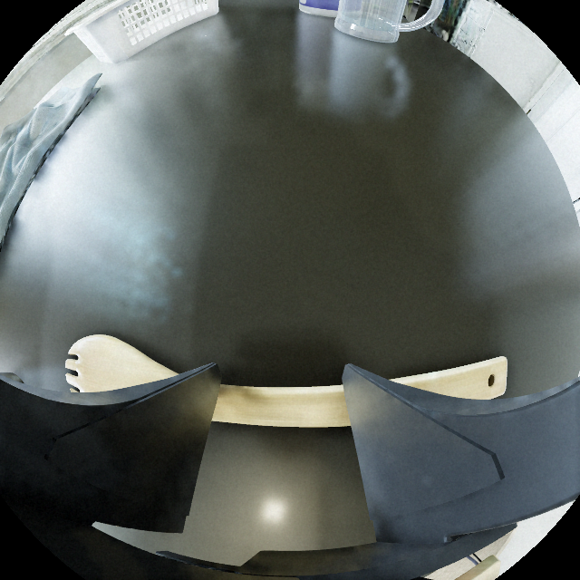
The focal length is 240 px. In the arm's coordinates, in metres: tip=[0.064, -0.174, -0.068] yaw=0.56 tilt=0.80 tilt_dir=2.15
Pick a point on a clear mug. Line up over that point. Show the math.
Clear mug: pixel (369, 27)
Spot straight below the gripper: (282, 368)
Offset right in the image ≈ 0.105 m
Offset up in the image ≈ 0.385 m
Image right, in the arm's axes = (cos(yaw), sin(yaw)) = (cos(0.56), sin(0.56)) = (0.847, 0.531)
Image up, in the arm's axes = (-sin(yaw), cos(yaw)) = (-0.531, 0.847)
Move = offset right × image right + offset up × image up = 0.105 × (0.847, 0.531) + 0.385 × (-0.531, 0.847) = (-0.116, 0.382) m
Goal = tip + move = (0.064, -0.174) + (-0.116, 0.382) = (-0.052, 0.208) m
Length of the move = √((-0.116)² + 0.382²) = 0.399 m
Lined up before the move (within 0.02 m)? 0.399 ≥ 0.02, so no
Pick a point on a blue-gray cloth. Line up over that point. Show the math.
Blue-gray cloth: pixel (80, 111)
Spot straight below the gripper: (282, 368)
Offset right in the image ≈ -0.279 m
Offset up in the image ≈ 0.284 m
Image right, in the arm's axes = (cos(yaw), sin(yaw)) = (cos(0.56), sin(0.56)) = (0.847, 0.531)
Image up, in the arm's axes = (-sin(yaw), cos(yaw)) = (-0.531, 0.847)
Move = offset right × image right + offset up × image up = -0.279 × (0.847, 0.531) + 0.284 × (-0.531, 0.847) = (-0.387, 0.092) m
Goal = tip + move = (0.064, -0.174) + (-0.387, 0.092) = (-0.323, -0.082) m
Length of the move = √((-0.387)² + 0.092²) = 0.398 m
Lined up before the move (within 0.02 m)? 0.398 ≥ 0.02, so no
